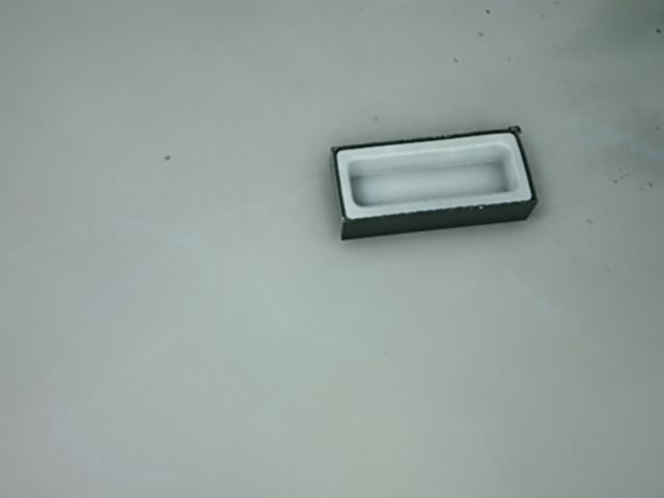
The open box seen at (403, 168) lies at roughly 36.7 cm from the camera.
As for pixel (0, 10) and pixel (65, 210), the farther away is pixel (0, 10).
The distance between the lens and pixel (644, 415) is 32.1 cm.
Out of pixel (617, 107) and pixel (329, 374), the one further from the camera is pixel (617, 107).
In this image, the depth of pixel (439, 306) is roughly 34.1 cm.
